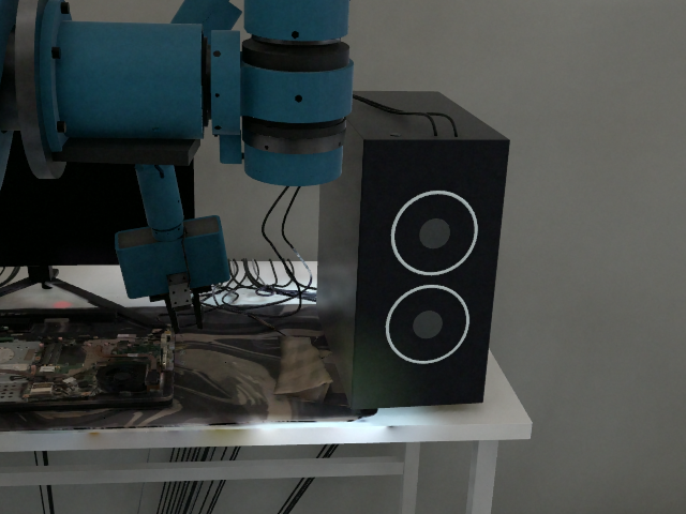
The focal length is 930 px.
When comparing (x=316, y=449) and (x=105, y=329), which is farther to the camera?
(x=316, y=449)

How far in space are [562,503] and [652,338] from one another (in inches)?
16.98

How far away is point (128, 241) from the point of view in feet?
4.08

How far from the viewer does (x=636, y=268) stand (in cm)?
191.1

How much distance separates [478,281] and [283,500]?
0.99 metres

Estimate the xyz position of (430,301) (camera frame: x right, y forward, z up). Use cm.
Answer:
(11.3, 120.3, -5.7)

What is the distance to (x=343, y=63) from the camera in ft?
2.72

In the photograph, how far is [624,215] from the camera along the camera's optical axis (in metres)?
1.87

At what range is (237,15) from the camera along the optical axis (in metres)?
1.17

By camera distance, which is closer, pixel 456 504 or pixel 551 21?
pixel 551 21

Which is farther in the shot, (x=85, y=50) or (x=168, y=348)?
(x=168, y=348)

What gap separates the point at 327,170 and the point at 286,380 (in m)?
0.52

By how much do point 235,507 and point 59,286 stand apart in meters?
0.70

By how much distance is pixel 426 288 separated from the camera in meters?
1.20

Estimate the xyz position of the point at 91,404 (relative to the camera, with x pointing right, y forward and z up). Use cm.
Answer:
(-33.0, 123.0, -19.4)

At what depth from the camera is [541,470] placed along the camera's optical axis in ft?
6.75

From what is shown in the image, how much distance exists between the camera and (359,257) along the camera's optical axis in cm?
116.6
